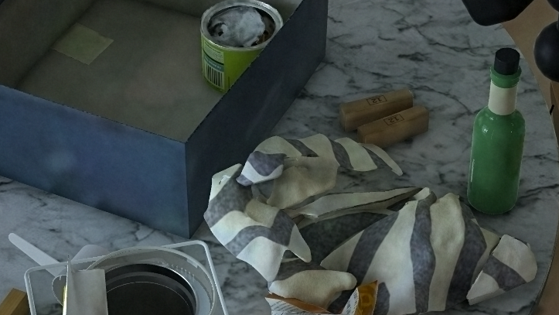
(1) Is the green bottle @ 489,196 out past 9 feet from the camera?
Solution: No.
(2) what depth is the surface at 189,48 at
[feet] Number only.
Solution: 6.1
(3) Guess how far the striped cloth @ 423,236 is from the lens. [feet] Number only.
Solution: 5.2
(4) How far back from the lens is the surface at 35,126 in feet? Number only.
Solution: 5.4
(5) Not the pixel distance, the real one: how far is the surface at 83,26 from the striped cloth @ 423,236 in feet? Number only.
Solution: 1.6
(6) The green bottle @ 489,196 from the surface at 189,48, distance in feet? Number only.
Solution: 1.3
(7) What's the camera depth reading for the surface at 64,73 in feet? Number only.
Solution: 6.0
